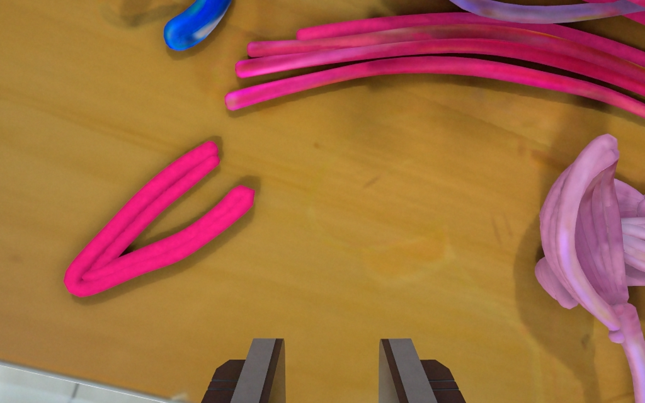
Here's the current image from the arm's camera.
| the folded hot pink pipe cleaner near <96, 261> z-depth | 234 mm |
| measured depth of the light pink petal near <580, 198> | 229 mm |
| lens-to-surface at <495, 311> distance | 277 mm |
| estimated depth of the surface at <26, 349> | 239 mm |
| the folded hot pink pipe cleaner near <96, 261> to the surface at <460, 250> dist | 137 mm |
